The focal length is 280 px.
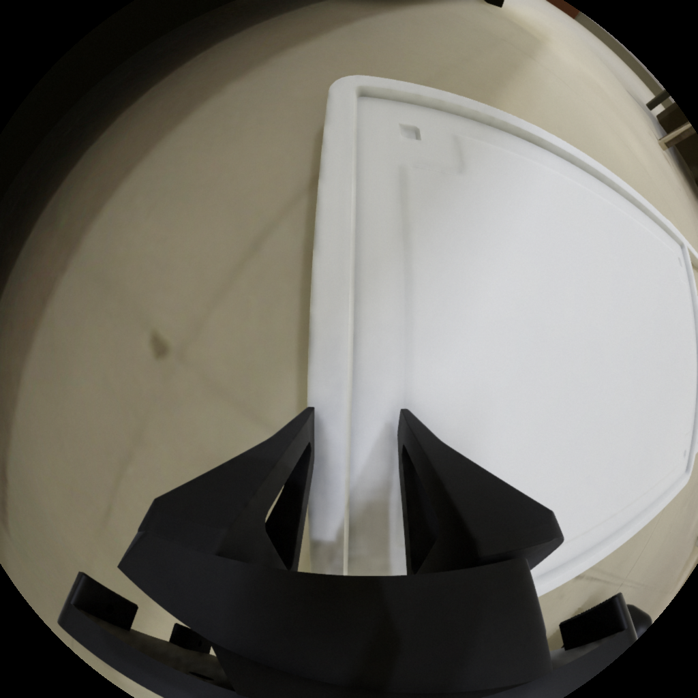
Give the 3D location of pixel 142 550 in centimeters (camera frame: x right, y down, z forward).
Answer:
(-3.5, 3.4, 3.0)

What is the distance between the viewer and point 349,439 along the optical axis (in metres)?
0.116

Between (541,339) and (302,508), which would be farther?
(541,339)

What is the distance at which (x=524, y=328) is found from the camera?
130mm

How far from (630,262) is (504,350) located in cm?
18.7

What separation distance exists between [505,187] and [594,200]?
0.367ft

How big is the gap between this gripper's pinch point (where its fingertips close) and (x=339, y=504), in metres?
0.039

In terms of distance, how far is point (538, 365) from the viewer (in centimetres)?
13.0

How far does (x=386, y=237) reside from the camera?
5.01 inches

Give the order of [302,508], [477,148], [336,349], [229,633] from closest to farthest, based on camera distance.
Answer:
[229,633] → [302,508] → [336,349] → [477,148]

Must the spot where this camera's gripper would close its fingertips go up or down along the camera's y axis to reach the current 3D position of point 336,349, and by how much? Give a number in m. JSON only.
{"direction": "up", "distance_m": 0.029}

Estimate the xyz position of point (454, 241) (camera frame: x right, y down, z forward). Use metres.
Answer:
(0.054, -0.054, 0.129)

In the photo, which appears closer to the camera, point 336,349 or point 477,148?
point 336,349

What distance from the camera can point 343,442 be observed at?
0.111 m

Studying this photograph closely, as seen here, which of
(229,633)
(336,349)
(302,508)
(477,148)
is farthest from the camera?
(477,148)

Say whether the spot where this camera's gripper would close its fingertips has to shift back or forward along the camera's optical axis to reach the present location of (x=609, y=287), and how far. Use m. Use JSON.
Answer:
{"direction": "forward", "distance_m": 0.030}

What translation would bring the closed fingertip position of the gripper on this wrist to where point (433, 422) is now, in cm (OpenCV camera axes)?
(3.5, 0.5, 0.8)

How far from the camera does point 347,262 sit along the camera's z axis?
116mm

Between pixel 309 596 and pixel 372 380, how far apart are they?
97mm

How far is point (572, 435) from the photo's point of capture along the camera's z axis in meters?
0.131

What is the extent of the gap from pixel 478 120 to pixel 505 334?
0.158 meters

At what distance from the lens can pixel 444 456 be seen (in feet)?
0.217

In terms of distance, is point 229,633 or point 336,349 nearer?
point 229,633

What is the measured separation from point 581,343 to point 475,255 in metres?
0.093

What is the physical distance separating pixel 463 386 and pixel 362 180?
115 millimetres

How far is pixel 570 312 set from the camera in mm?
135

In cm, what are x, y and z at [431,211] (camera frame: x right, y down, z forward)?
(4.2, -7.0, 12.9)
